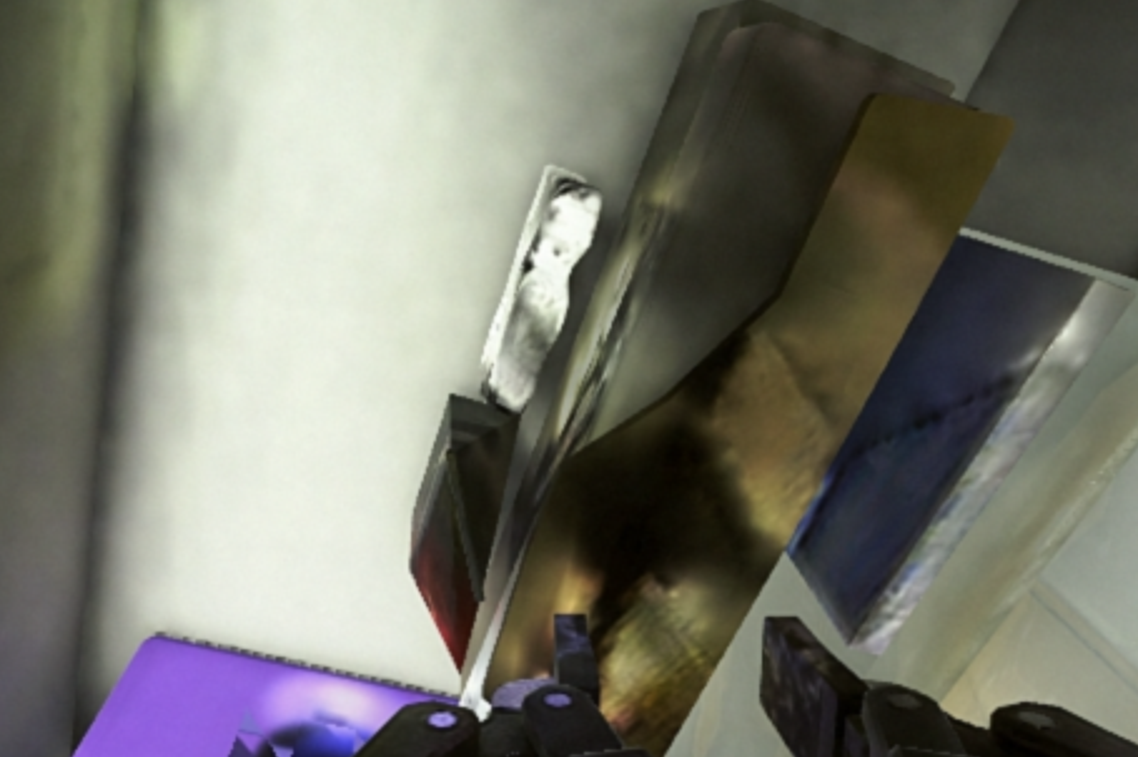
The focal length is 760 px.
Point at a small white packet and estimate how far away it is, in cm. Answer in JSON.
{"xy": [572, 214], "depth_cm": 28.0}
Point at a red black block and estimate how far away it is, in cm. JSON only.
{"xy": [480, 469], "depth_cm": 29.8}
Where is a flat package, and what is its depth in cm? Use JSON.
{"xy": [783, 409], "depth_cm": 25.6}
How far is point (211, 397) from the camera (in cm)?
36.5
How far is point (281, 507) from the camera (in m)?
0.395
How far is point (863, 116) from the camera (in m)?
0.219
